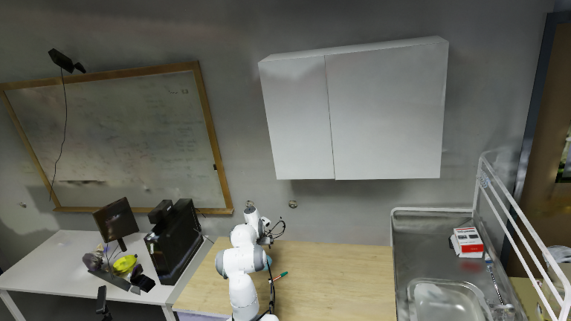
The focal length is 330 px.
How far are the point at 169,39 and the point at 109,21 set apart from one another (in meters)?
0.444

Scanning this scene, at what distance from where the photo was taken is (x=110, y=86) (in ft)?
8.073

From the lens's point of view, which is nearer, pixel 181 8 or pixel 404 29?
pixel 404 29

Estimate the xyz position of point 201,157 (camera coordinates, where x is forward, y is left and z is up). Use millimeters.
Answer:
(2564, 656, 26)

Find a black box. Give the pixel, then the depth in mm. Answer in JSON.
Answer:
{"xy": [172, 249], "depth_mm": 2255}

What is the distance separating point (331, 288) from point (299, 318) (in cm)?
26.0

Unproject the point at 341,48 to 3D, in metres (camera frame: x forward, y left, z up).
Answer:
(1.899, -0.326, 0.650)

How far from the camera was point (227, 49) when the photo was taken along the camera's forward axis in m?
2.158

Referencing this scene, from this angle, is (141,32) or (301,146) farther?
(141,32)

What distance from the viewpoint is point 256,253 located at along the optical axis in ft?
4.427

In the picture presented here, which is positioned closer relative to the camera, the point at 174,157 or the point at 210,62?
the point at 210,62

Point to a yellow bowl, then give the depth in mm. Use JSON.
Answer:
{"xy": [120, 264], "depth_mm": 2496}

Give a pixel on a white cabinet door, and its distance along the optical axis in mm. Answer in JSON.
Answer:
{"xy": [378, 123], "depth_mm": 1846}

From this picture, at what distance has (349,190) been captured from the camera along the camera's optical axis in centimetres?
242.6

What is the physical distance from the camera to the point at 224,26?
2097mm

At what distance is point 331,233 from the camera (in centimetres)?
263.4

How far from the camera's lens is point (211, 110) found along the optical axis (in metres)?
2.379

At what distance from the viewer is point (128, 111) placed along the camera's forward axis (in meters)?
2.525

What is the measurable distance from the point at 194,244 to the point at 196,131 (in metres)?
0.876

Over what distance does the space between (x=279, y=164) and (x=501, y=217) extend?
5.211 ft
